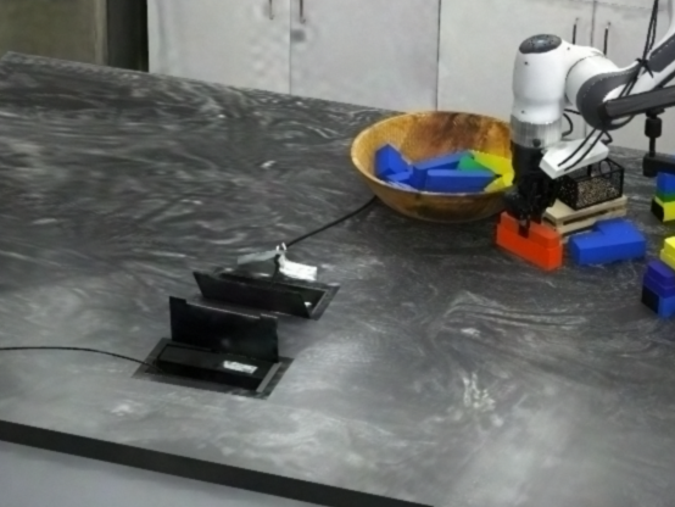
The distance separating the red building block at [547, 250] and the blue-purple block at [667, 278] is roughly 0.21 m.
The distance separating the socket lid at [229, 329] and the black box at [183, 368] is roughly 0.10 m.
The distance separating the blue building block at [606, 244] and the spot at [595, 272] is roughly 0.06 m.
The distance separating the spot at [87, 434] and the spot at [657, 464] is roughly 0.89 m.
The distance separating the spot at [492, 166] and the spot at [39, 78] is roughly 1.01 m.
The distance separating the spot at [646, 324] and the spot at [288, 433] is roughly 0.70 m.
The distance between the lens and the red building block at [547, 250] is 4.37 m.
